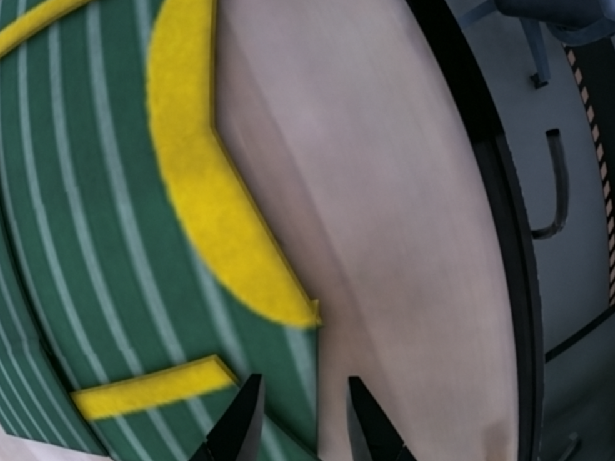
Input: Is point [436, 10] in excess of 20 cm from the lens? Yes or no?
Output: No.
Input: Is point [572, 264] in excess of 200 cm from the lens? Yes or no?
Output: No.
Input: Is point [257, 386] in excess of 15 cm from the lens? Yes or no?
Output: No.
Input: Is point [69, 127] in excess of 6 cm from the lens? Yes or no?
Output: Yes.
